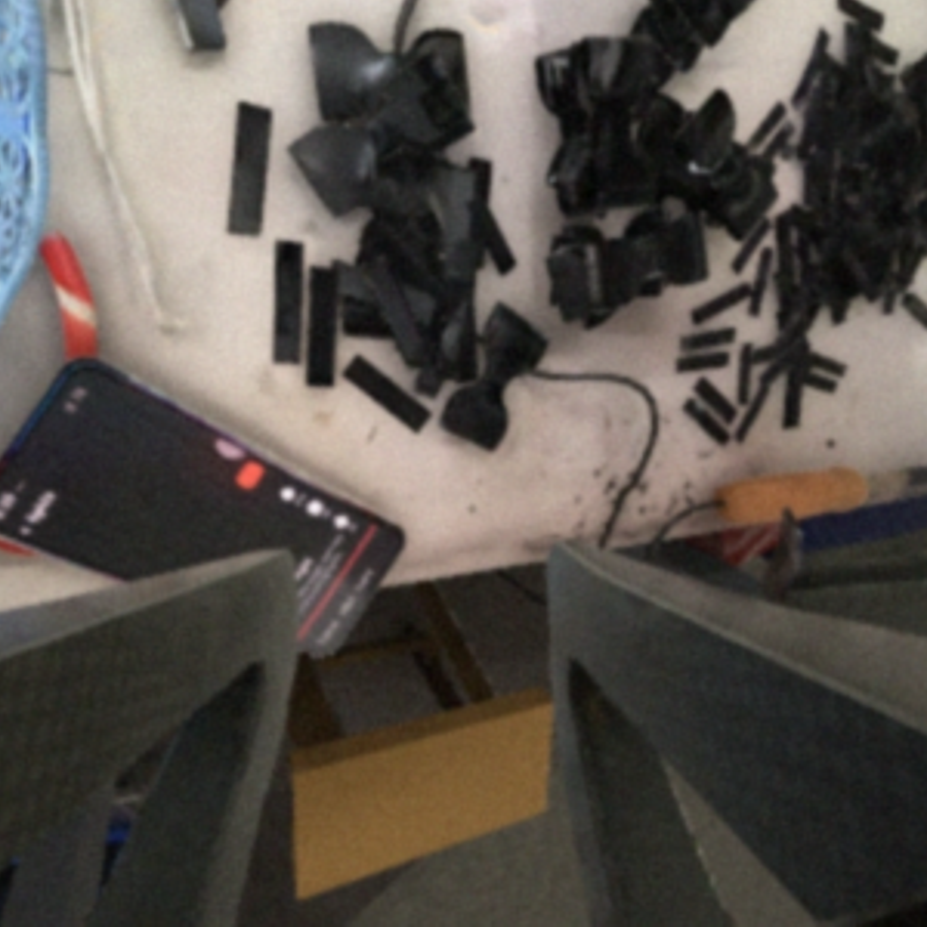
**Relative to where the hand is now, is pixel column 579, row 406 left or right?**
Right.

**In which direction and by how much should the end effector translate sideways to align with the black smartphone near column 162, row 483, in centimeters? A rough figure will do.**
10 centimeters to the left.

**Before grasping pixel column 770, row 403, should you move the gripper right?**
Yes.

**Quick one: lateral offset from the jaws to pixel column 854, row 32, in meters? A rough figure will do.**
0.23 meters to the right.

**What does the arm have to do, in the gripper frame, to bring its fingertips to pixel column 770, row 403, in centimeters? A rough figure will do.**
21 centimeters to the right; 5 centimeters down; 29 centimeters forward.

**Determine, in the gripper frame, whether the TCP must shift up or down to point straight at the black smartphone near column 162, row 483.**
Down.

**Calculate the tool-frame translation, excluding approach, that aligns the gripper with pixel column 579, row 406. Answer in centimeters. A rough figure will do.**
8 centimeters to the right; 4 centimeters down.

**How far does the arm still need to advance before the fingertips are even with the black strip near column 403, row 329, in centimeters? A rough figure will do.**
19 centimeters.

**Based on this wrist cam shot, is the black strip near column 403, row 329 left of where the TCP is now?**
Yes.

